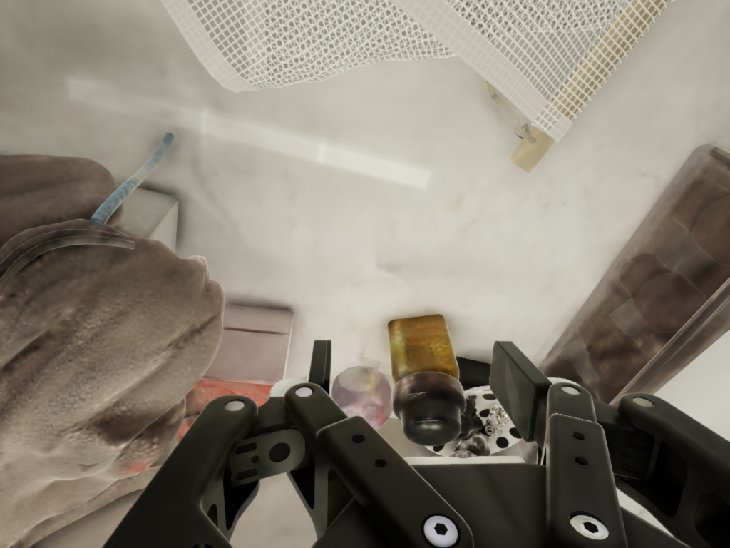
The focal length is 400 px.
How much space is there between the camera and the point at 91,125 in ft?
0.654

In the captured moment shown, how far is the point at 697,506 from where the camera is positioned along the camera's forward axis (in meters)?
0.096

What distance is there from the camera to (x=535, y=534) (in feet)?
0.244

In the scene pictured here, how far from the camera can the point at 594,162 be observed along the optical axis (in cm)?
22.4

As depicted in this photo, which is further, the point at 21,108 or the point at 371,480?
the point at 21,108

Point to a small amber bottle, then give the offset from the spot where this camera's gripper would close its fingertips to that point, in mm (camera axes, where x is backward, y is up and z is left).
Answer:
(425, 354), offset (-91, -18, -21)

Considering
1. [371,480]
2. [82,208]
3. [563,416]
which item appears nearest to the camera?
[371,480]

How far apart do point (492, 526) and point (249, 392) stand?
0.198 meters

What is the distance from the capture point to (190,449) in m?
0.090

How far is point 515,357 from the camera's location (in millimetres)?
146

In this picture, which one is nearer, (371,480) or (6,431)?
(371,480)

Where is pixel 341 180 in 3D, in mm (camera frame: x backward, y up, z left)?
(-223, 52, 13)

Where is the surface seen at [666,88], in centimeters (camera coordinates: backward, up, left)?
(-20.2, 9.4, -15.3)

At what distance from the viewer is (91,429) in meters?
0.164

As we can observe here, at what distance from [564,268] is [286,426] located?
0.746 feet

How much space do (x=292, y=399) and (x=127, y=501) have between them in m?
0.224

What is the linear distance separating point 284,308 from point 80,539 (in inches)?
6.95

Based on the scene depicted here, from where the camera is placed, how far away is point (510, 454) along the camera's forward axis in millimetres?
366
